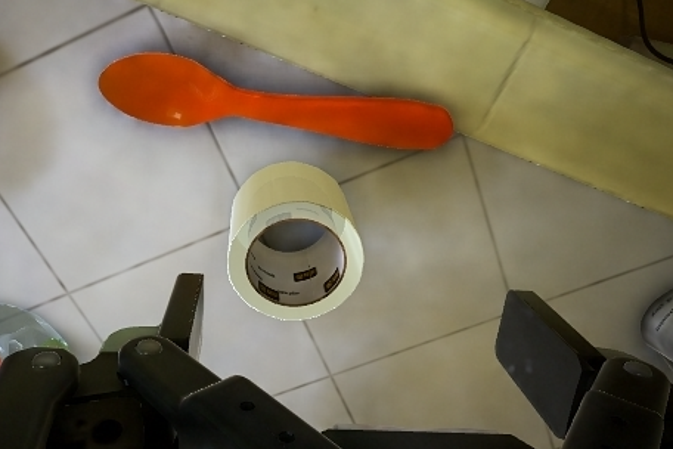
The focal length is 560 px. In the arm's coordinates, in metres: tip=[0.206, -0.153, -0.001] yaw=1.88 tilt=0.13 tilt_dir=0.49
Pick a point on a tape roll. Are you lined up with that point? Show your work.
Tape roll: pixel (315, 271)
Where the gripper would land: (320, 207)
Gap right in the image: about 0.005 m
Gap up in the image: about -0.044 m
Image right, in the arm's axes = (cos(yaw), sin(yaw)) = (cos(1.88), sin(1.88)) = (-0.304, 0.953)
Image up, in the arm's axes = (-sin(yaw), cos(yaw)) = (-0.953, -0.304)
Move = gap right * image right + gap up * image up = 0.005 * (-0.304, 0.953) + (-0.044) * (-0.953, -0.304) = (0.040, 0.018) m
Goal = tip + move = (0.206, -0.153) + (0.040, 0.018) = (0.246, -0.135) m
Distance to move = sqrt(0.040^2 + 0.018^2) = 0.044 m
Lined up (within 0.02 m)? 0.044 >= 0.02, so no
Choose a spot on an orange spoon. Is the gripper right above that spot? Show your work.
Orange spoon: pixel (197, 98)
Where the gripper would land: (320, 207)
Gap right in the image: about -0.053 m
Gap up in the image: about 0.029 m
Image right, in the arm's axes = (cos(yaw), sin(yaw)) = (cos(1.88), sin(1.88)) = (-0.304, 0.953)
Image up, in the arm's axes = (-sin(yaw), cos(yaw)) = (-0.953, -0.304)
Move = gap right * image right + gap up * image up = -0.053 * (-0.304, 0.953) + 0.029 * (-0.953, -0.304) = (-0.012, -0.059) m
Goal = tip + move = (0.206, -0.153) + (-0.012, -0.059) = (0.194, -0.212) m
Distance to move = sqrt((-0.012)^2 + (-0.059)^2) = 0.060 m
Lined up (within 0.02 m)? 0.060 >= 0.02, so no
